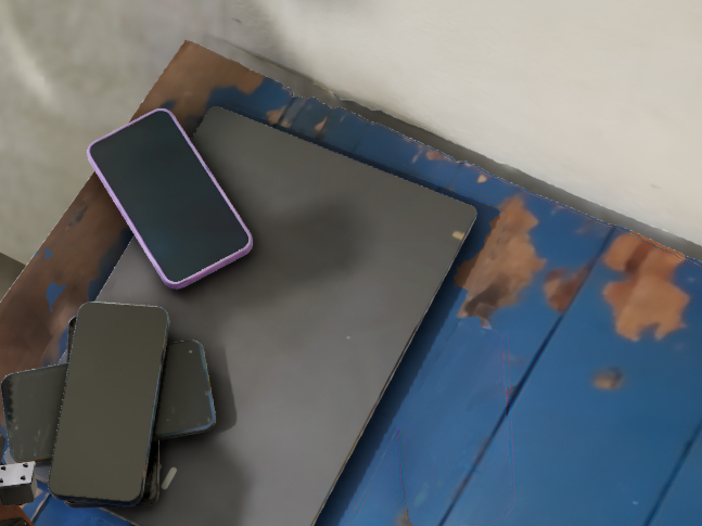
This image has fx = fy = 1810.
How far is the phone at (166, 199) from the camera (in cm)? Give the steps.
Real span ≈ 8.2 cm
Edges: (128, 223), (211, 172)
Span in pixels = √((211 − 128)² + (223 − 172)²) = 97 px
Depth = focal length × real span / span in pixels = 1810 × 8.2 / 97 = 153.0 cm
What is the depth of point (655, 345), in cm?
144.3
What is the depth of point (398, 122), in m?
1.589
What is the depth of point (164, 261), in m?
1.483
